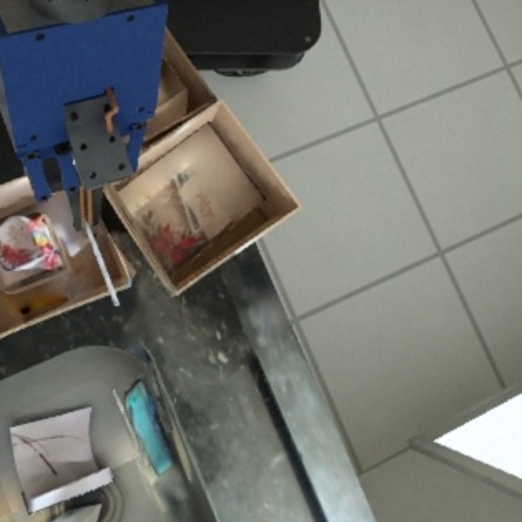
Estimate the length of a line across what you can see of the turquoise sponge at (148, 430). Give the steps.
Real size ≈ 10.2 cm
Endpoints: (131, 387), (165, 471)
Apparent size = √((165 - 131)² + (471 - 387)²) = 91 px
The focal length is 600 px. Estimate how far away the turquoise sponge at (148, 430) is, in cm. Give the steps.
Depth = focal length × real size / apparent size = 600 × 10.2 / 91 = 67.3 cm
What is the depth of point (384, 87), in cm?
174.6
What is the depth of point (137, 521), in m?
0.79
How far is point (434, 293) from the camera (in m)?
1.65
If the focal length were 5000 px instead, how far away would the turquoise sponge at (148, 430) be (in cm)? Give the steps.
Depth = focal length × real size / apparent size = 5000 × 10.2 / 91 = 560.4 cm
